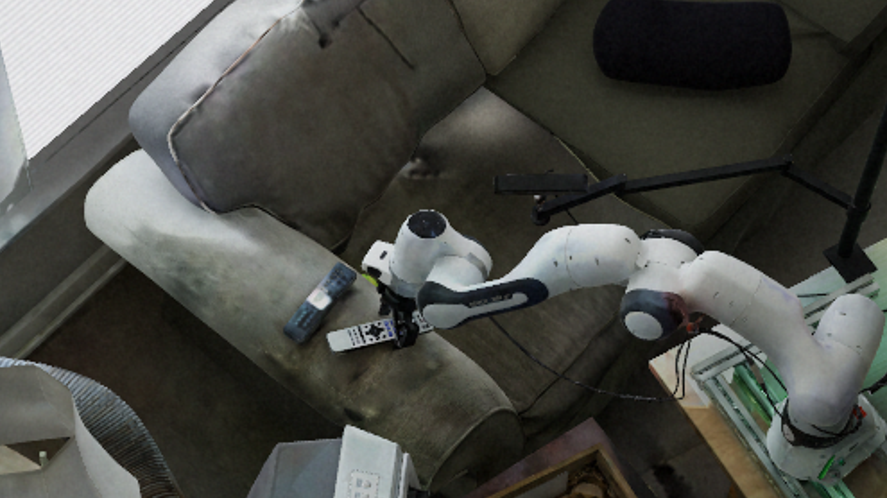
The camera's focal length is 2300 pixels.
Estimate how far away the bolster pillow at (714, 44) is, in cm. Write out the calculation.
Real size ≈ 42.6 cm
Edges: (593, 38), (791, 49)
Size in the image = √((791 - 593)² + (49 - 38)²) = 198 px
Distance = focal length × real size / size in the image = 2300 × 42.6 / 198 = 494.8 cm
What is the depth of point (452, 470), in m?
4.37
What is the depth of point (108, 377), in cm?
511.6
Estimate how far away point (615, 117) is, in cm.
499.1
